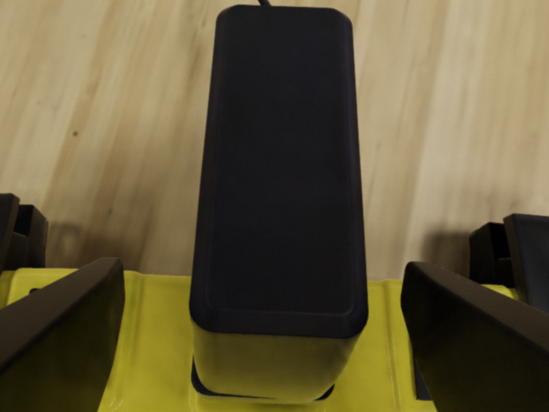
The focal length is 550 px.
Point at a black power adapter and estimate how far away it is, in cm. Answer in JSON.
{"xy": [299, 164], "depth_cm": 10.0}
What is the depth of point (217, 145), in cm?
10.2
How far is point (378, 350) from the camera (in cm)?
16.0
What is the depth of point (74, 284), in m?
0.091
